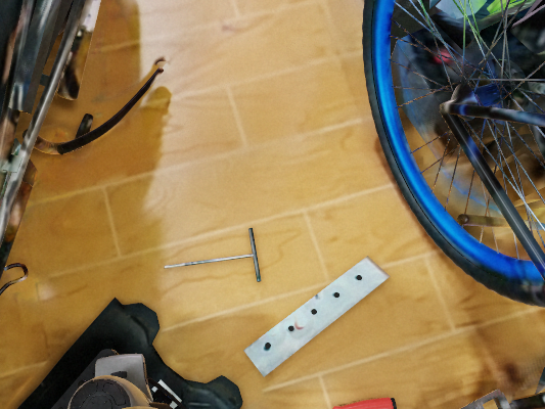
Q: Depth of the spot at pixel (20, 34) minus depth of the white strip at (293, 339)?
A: -29.3 cm
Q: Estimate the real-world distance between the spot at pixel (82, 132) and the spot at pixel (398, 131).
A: 59.5 cm
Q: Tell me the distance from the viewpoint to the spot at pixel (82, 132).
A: 130.4 cm
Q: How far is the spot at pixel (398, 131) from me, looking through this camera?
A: 126.7 cm
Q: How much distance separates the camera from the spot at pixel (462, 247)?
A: 117.2 cm
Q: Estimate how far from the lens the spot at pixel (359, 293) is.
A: 123.4 cm
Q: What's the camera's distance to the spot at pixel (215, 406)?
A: 114.6 cm
